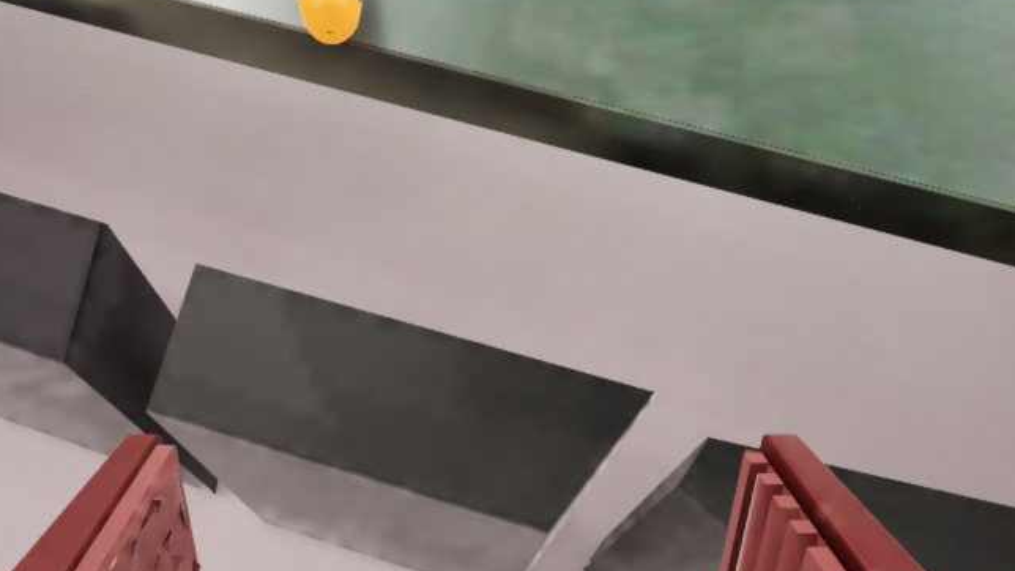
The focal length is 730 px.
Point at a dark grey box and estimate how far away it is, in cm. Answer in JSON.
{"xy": [431, 409], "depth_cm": 55.6}
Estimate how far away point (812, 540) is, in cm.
7.1
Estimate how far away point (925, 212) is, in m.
0.244
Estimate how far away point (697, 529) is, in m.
0.565
